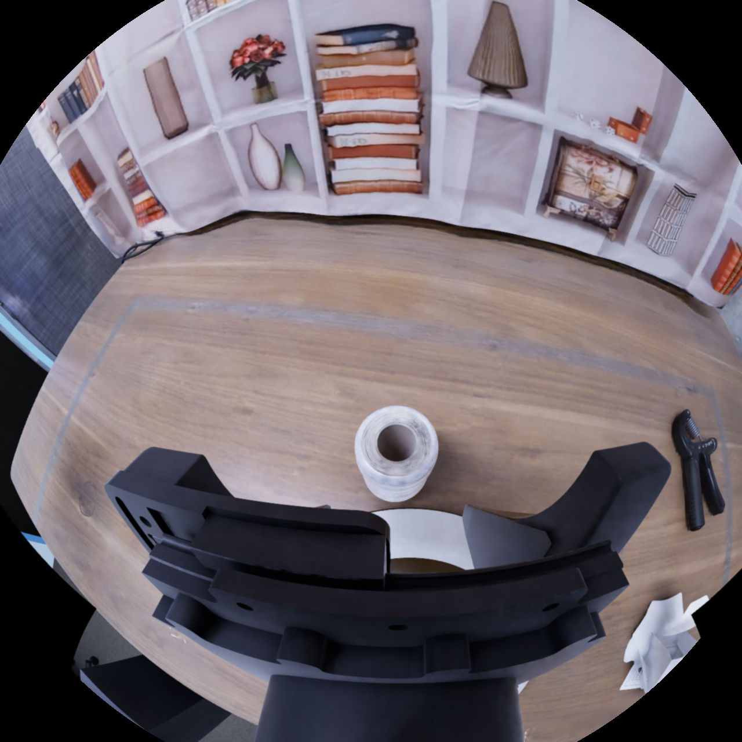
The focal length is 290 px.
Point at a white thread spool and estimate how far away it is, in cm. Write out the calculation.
Position in the image: (393, 475)
Edges: (355, 453), (438, 453)
Apparent span = 438 - 355 = 83 px
Real span ~ 4.6 cm
Depth = focal length * real span / apparent span = 290 * 4.6 / 83 = 16.1 cm
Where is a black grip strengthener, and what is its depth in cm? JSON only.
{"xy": [690, 455], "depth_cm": 18.8}
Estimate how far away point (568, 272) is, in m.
0.370
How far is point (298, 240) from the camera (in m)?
0.441
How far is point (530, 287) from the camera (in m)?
0.354
